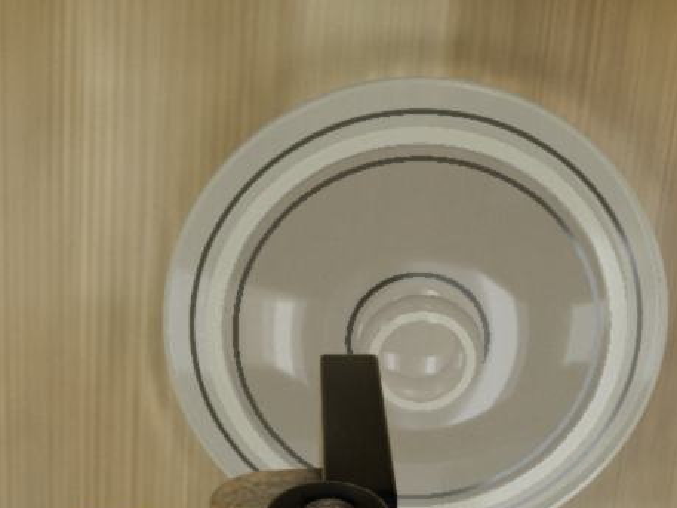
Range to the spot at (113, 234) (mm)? 247mm.
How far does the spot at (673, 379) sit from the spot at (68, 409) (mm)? 117mm.
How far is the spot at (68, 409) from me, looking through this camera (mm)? 258mm.
